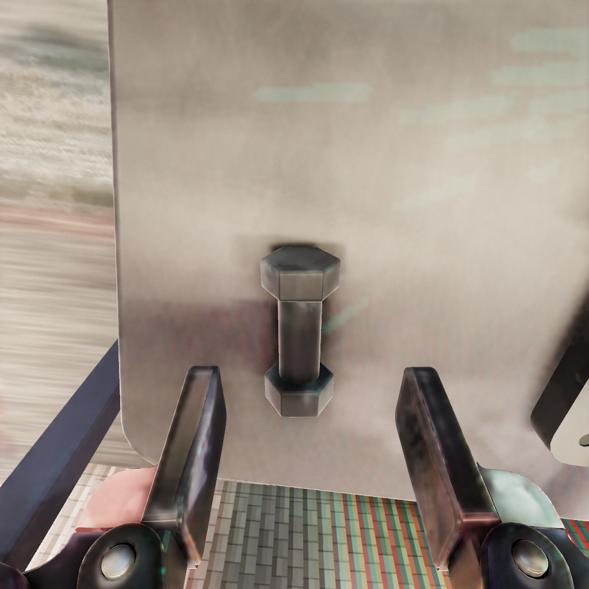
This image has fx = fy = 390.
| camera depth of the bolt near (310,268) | 0.099 metres |
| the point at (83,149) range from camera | 0.771 metres |
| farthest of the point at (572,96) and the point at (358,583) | the point at (358,583) |
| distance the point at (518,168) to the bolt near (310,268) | 0.064 metres |
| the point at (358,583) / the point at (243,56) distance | 1.175 metres |
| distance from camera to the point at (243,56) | 0.095 metres |
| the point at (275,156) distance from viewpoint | 0.105 metres |
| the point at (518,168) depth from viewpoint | 0.106 metres |
